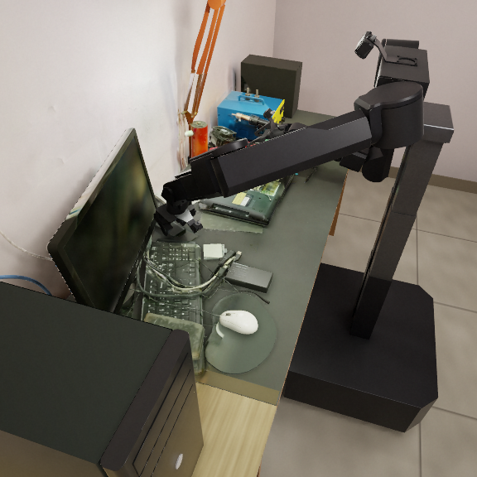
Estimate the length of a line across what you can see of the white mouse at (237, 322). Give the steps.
Physical size ≈ 9.3 cm
Edges: (220, 322), (257, 322)
Size in the image = 257 − 220 = 37 px
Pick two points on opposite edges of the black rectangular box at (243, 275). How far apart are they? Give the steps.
Physical size ≈ 12.7 cm
Edges: (227, 271), (270, 283)
Size in the image = √((270 − 227)² + (283 − 271)²) = 45 px
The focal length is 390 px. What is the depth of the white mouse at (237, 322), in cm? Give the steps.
Distance = focal length × physical size ÷ size in the image = 390 × 9.3 ÷ 37 = 98.0 cm
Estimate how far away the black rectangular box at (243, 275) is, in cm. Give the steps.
Distance = focal length × physical size ÷ size in the image = 390 × 12.7 ÷ 45 = 110.1 cm
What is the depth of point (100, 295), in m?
0.867
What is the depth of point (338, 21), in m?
2.425
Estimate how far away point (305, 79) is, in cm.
270.3
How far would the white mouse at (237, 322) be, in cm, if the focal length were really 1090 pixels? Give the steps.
Distance = focal length × physical size ÷ size in the image = 1090 × 9.3 ÷ 37 = 274.0 cm
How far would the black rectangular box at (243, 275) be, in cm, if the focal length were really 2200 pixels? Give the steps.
Distance = focal length × physical size ÷ size in the image = 2200 × 12.7 ÷ 45 = 620.9 cm
